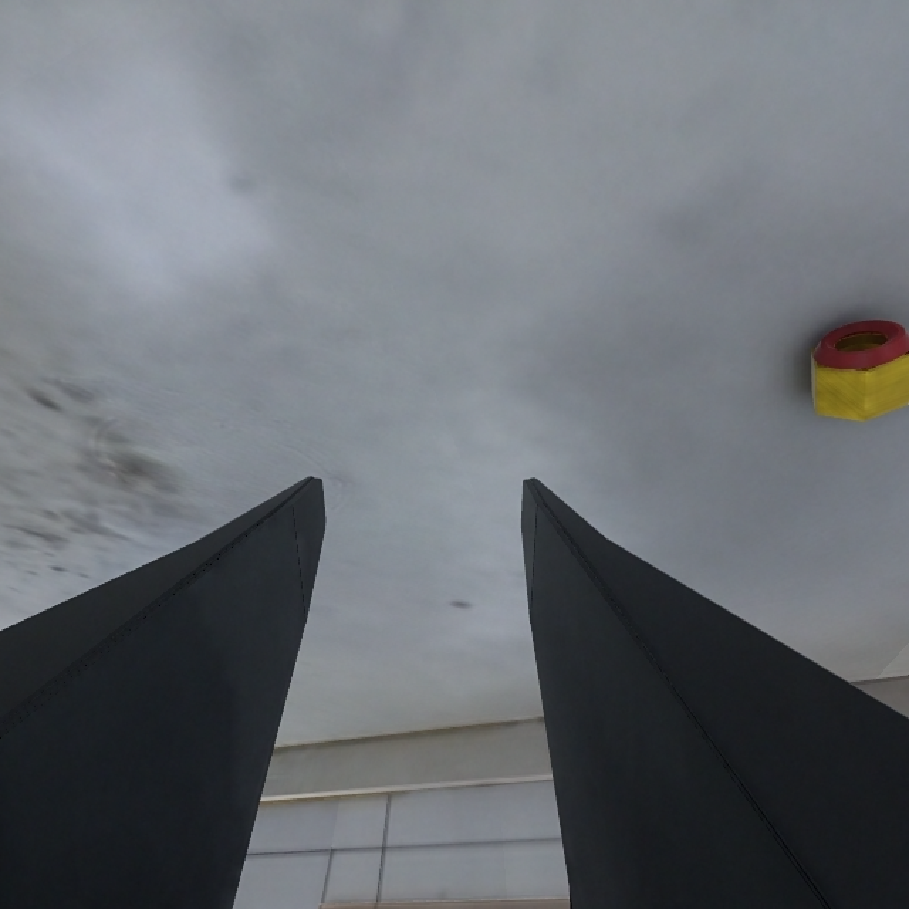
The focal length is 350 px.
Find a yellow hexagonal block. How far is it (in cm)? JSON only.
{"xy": [842, 358], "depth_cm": 11.5}
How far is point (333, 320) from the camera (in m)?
0.123
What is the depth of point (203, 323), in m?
0.123
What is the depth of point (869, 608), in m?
0.235
